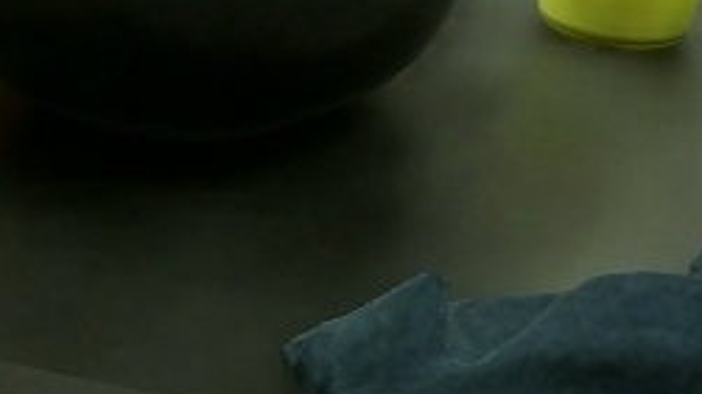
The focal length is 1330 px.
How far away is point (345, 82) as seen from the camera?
35.2 cm

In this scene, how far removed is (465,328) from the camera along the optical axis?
29.7 centimetres

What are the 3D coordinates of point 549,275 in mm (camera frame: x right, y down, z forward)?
(49, 19, 333)

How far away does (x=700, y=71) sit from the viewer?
0.475 m

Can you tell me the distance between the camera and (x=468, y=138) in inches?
15.85

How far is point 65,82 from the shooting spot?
33.5cm

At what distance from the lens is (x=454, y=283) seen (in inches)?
12.78

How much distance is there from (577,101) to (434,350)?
185 mm

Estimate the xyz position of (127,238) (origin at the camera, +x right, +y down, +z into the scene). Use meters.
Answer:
(-0.055, 0.010, 0.329)

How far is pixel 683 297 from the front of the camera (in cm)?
27.3

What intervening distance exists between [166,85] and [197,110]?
13 millimetres

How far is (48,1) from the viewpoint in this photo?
1.039ft

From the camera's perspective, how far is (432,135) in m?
0.402

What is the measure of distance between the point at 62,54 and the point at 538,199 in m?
0.135

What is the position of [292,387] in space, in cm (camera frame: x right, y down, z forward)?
(-1.2, 4.0, 28.1)
